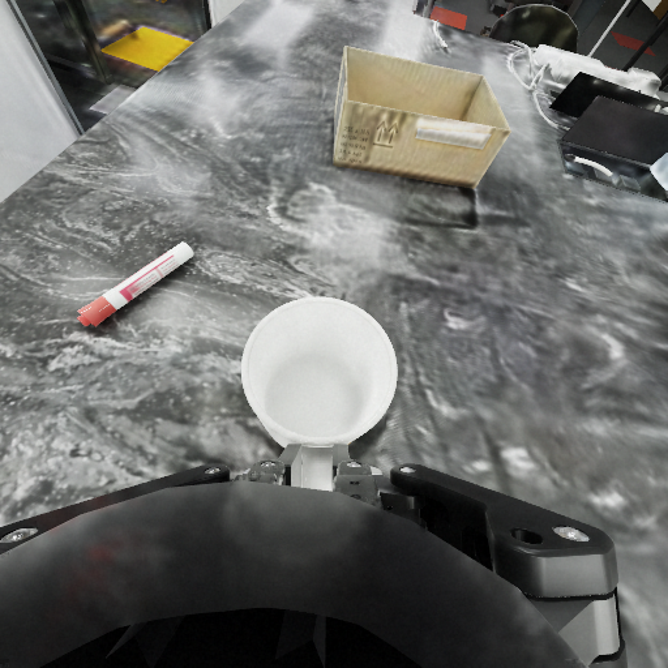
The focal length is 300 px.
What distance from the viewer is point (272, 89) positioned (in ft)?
1.70

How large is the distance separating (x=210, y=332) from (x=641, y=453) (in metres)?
0.45

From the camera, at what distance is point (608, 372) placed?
1.140ft

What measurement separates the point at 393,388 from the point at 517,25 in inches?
57.63

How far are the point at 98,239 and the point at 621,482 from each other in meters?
0.58

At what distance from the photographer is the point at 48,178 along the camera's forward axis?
1.146ft

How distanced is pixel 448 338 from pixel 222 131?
434 mm

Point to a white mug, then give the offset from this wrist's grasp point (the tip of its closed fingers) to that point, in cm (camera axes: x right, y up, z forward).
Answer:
(307, 398), offset (-1.4, 1.2, 10.2)

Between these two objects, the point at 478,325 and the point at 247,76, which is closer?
the point at 478,325

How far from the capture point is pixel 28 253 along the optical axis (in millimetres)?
300

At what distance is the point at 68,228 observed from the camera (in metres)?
0.32

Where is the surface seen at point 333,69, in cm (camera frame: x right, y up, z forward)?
(-0.1, 51.8, 59.0)

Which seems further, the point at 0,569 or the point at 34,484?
the point at 34,484

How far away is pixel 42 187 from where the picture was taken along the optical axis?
342mm

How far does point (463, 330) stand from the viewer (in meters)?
0.34

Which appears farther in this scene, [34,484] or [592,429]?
[592,429]

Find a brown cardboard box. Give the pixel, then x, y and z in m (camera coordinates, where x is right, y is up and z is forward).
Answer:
(437, 141), at (0.142, 0.264, 0.413)

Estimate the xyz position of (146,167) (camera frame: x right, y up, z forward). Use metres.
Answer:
(-0.238, 0.212, 0.383)

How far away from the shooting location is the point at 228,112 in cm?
46.7
